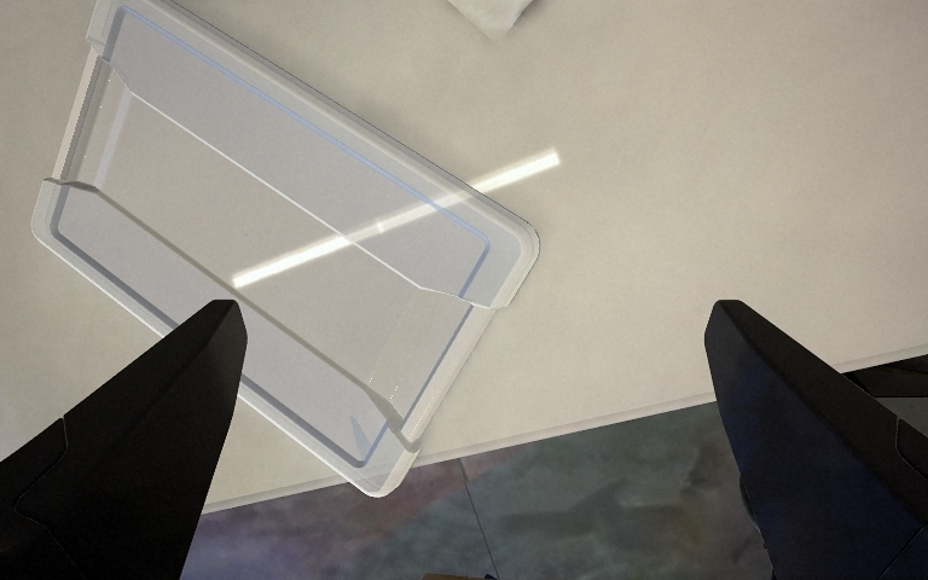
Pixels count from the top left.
Which way is the spot at x=701, y=151 from the gripper, left or right?
Answer:
Right.
Is the spot at x=531, y=77 to your left, gripper-wise?
Answer:
No.
How far does the hand have to reach forward to get level with the spot at x=701, y=151?
Answer:
0.150 m.
How far laterally do the gripper fingers have to travel to be aligned with the spot at x=487, y=183?
Answer:
Right by 0.009 m.
How far must the jaws travel forward to reach the level of the spot at x=487, y=183?
Answer:
0.170 m.
